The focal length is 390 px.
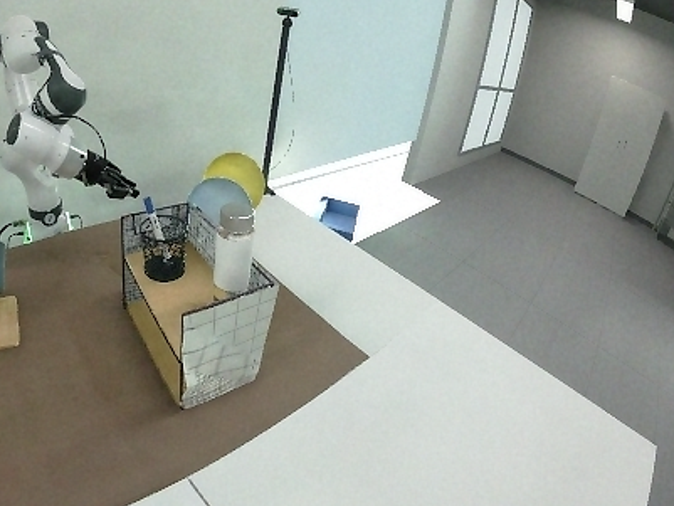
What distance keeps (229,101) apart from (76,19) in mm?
862

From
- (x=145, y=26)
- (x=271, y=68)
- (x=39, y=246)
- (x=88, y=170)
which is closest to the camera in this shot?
(x=88, y=170)

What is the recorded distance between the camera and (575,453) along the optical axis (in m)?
0.695

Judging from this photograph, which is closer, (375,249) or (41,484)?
(41,484)

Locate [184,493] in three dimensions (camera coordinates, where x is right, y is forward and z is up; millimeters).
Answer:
(-221, 502, -394)

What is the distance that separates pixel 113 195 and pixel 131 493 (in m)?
0.615

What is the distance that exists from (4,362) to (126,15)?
1.302m

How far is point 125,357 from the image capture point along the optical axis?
0.676 meters

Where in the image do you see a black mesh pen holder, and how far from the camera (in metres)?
[168,276], 0.677 metres

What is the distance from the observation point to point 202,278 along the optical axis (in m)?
0.706

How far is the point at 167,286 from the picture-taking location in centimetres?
66.1

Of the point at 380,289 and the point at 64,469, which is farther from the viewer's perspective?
the point at 380,289

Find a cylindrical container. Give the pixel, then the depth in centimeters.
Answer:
(241,231), 53.8 centimeters

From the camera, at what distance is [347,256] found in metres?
1.165

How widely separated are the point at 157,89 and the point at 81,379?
1281mm

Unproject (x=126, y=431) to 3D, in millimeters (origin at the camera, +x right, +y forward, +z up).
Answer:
(-345, 553, -324)

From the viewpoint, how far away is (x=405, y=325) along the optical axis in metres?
0.964

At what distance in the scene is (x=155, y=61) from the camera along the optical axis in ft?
4.354

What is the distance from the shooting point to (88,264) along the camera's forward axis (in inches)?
33.52
